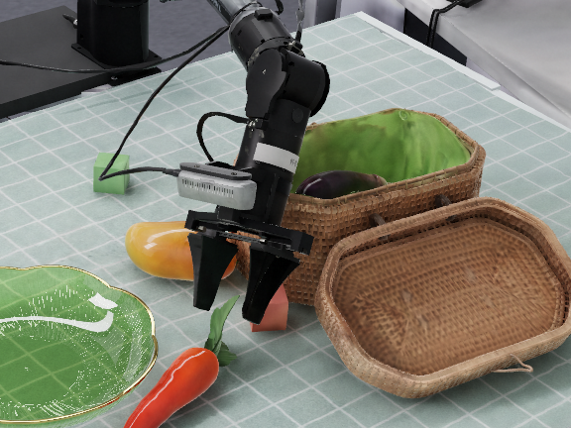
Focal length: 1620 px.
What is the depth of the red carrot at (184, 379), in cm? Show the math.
Real size ≈ 3.9 cm
Opposite edges: (169, 367), (202, 394)
Apparent size = √((202 - 169)² + (394 - 367)²) = 43 px
Distance from the camera = focal length · real size / apparent size = 1620 · 3.9 / 43 = 146.9 cm
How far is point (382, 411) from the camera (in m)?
1.521
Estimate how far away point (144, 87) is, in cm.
203.1
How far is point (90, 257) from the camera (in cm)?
170.2
